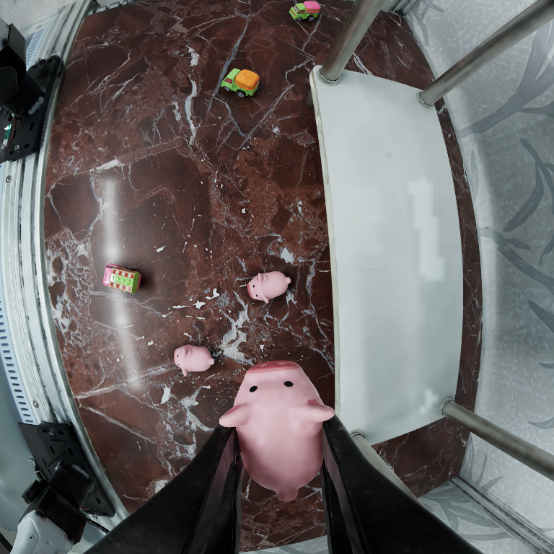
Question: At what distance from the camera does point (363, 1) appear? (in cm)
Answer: 13.9 centimeters

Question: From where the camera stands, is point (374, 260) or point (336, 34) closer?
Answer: Point (374, 260)

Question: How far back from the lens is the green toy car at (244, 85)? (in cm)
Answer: 29.0 centimeters

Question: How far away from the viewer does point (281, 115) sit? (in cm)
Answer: 33.0 centimeters

